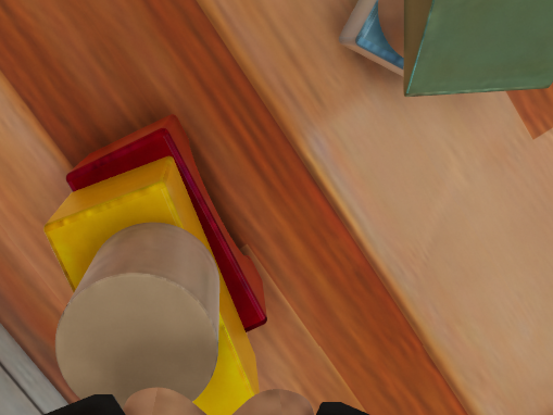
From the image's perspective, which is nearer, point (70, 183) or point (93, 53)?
point (70, 183)

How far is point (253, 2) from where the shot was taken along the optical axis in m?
0.180

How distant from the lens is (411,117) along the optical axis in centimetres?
19.3

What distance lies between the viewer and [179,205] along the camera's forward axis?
0.466 ft

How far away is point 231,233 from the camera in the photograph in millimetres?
198

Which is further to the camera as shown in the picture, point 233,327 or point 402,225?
point 402,225

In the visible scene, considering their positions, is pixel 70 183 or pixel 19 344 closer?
pixel 70 183

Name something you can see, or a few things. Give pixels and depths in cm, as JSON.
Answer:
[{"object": "green wedge block", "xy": [524, 8], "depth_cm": 11.1}]

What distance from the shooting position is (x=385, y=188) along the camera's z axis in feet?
0.651

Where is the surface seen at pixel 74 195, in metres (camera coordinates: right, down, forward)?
(-0.050, -0.003, 0.155)

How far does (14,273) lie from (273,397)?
0.456 ft

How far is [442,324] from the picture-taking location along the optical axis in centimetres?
21.2

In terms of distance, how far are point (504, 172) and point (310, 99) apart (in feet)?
0.210

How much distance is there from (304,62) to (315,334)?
87 mm

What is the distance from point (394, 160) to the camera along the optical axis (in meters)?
0.196

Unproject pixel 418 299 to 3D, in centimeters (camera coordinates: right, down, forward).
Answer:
(4.5, 2.9, 20.9)

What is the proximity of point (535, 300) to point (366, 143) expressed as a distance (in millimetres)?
76

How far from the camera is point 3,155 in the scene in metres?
0.186
